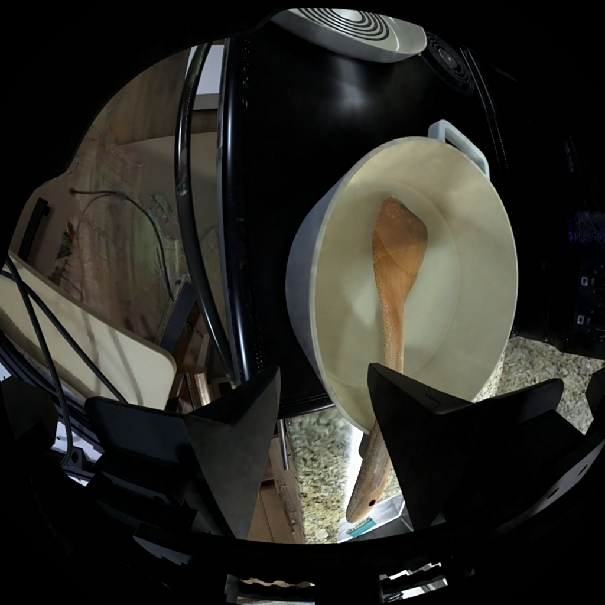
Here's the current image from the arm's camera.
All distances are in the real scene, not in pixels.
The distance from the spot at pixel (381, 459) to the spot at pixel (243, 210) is 9 in.
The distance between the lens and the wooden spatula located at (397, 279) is 9 in.
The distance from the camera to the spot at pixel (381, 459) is 5 in.
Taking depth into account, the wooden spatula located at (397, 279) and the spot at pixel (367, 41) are 15 in apart.
